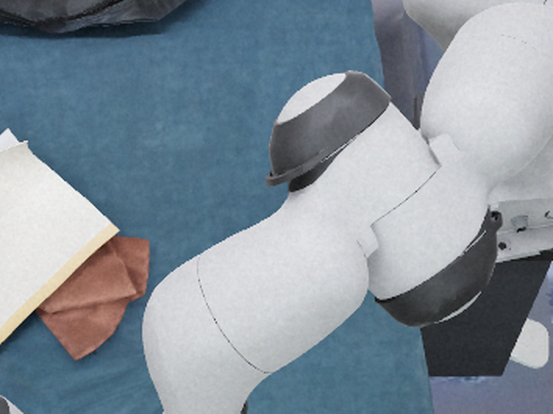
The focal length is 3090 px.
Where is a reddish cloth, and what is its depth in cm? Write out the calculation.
Location: (89, 310)
Endpoints: (56, 338), (149, 247)
Size in the image = sqrt((149 - 56)^2 + (338 - 247)^2) = 130 px
Real size ≈ 13.1 cm
Depth = focal length * real size / size in the image = 3090 * 13.1 / 130 = 311.4 cm
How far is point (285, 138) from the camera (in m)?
2.446
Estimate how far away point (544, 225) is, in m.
2.985
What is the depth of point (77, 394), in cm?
291.9
